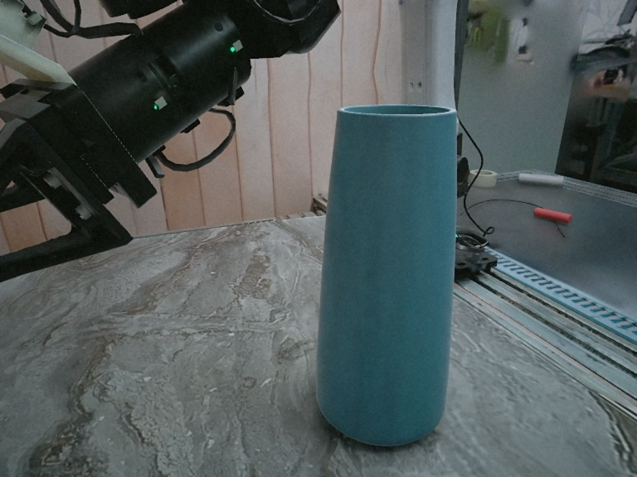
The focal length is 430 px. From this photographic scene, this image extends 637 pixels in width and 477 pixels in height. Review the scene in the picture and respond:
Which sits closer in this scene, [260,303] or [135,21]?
[260,303]

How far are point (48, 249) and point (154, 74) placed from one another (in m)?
0.109

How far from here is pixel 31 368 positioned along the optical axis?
0.373 m

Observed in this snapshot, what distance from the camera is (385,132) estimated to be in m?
0.225

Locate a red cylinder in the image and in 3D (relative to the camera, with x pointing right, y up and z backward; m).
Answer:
(560, 217), at (0.390, 0.034, -0.696)

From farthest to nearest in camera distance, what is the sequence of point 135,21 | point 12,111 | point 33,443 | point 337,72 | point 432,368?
point 337,72, point 135,21, point 33,443, point 432,368, point 12,111

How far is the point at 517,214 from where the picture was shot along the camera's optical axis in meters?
0.746

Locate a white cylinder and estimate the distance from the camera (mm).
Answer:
(542, 178), 920 mm

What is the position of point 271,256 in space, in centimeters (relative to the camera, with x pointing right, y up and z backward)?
(-6.4, -2.4, -59.0)

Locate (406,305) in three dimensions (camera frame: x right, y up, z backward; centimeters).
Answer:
(5.1, -3.9, -25.1)

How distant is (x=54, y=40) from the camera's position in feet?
2.083

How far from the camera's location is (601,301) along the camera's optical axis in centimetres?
47.2

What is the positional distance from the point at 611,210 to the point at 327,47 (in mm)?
586

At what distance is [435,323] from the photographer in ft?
0.864

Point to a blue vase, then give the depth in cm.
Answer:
(375,286), 24.9 cm

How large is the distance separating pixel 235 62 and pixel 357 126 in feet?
0.309

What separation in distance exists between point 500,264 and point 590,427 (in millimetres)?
276

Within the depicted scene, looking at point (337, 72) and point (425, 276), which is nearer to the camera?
point (425, 276)

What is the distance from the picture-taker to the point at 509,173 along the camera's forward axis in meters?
1.024

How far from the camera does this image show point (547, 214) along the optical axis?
2.339ft
